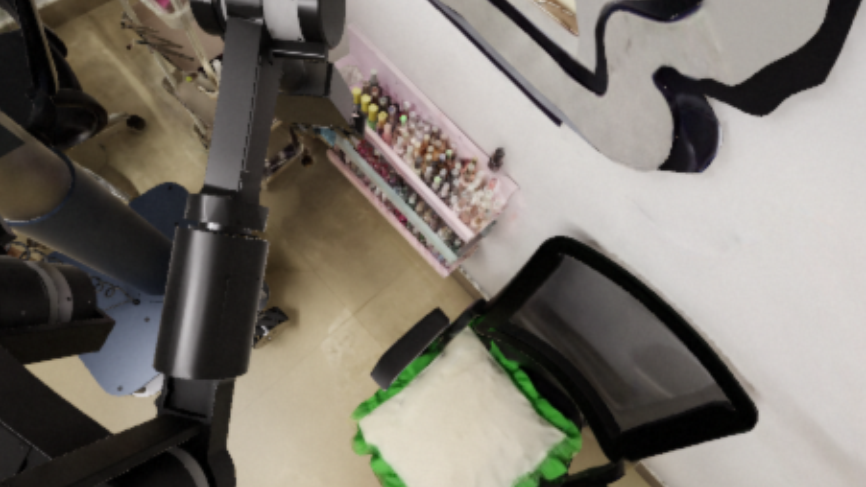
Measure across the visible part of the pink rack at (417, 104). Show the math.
True span: about 54.7 cm
Opposite edges: (349, 36), (510, 197)
Apparent span = sqrt((510 - 349)^2 + (197 - 36)^2) = 228 px
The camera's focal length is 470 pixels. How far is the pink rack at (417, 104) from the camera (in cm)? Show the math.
Depth = focal length * true span / apparent span = 470 * 54.7 / 228 = 112.8 cm
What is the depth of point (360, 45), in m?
1.120
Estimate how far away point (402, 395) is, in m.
1.176
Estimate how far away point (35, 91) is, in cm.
115.6
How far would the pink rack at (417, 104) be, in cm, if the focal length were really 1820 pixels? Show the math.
Depth = focal length * true span / apparent span = 1820 * 54.7 / 228 = 436.6 cm
